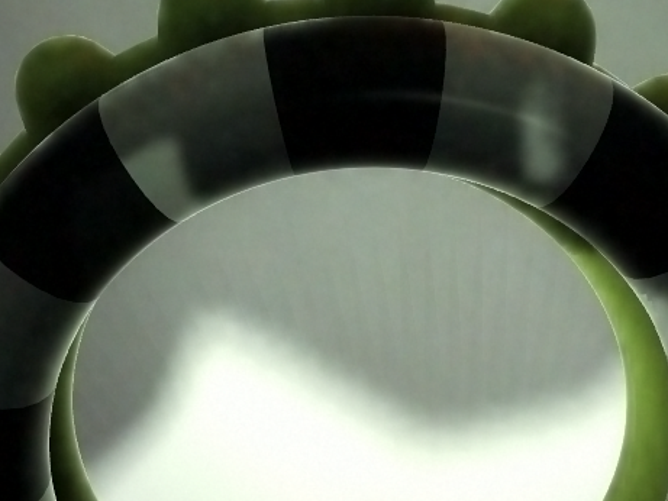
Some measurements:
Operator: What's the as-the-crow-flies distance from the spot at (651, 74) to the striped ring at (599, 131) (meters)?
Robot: 0.215m
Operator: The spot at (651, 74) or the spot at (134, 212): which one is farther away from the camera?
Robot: the spot at (651, 74)
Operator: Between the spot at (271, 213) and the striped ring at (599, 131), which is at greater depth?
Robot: the spot at (271, 213)
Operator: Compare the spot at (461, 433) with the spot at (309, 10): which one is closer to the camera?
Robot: the spot at (309, 10)
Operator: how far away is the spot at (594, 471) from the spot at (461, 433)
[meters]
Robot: 0.039m
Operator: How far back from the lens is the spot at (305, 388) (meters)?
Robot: 0.288m
